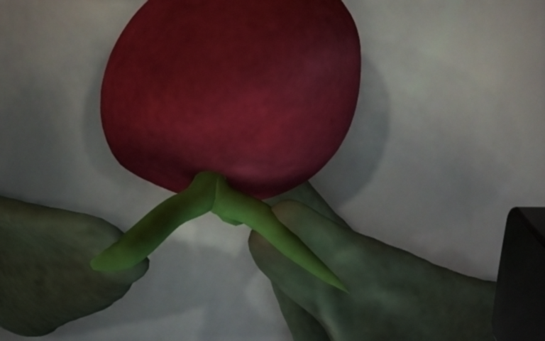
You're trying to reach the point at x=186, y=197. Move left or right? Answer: I'd say left.
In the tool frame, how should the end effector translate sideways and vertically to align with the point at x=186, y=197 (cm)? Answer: The gripper should go 1.1 centimetres left and 1.4 centimetres down.
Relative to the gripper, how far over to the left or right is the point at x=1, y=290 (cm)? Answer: My estimate is 6.7 centimetres left.
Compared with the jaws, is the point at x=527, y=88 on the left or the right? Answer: That's right.
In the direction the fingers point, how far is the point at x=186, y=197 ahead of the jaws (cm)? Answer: About 4.3 centimetres, forward only.
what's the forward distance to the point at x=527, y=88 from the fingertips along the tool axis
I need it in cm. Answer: 10.8 centimetres along the approach axis.
